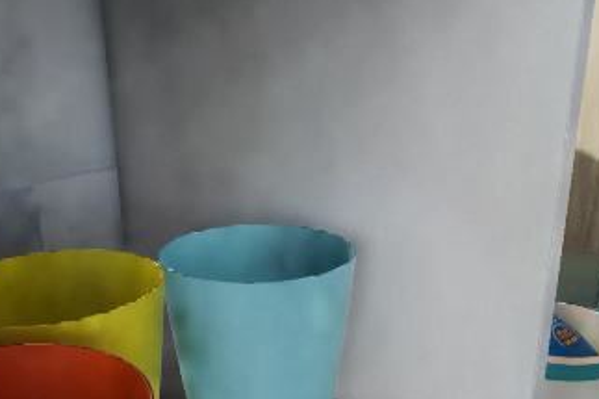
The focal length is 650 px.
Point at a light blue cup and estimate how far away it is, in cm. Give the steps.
Pixel: (269, 351)
Endpoints: (174, 342), (342, 342)
Span in the image = 342 - 174 = 168 px
Physical span ≈ 6.5 cm
Depth = focal length · physical span / span in the image = 650 · 6.5 / 168 = 25.1 cm
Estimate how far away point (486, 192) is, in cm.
23.0
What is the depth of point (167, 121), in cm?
35.5
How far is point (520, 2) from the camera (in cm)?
20.6
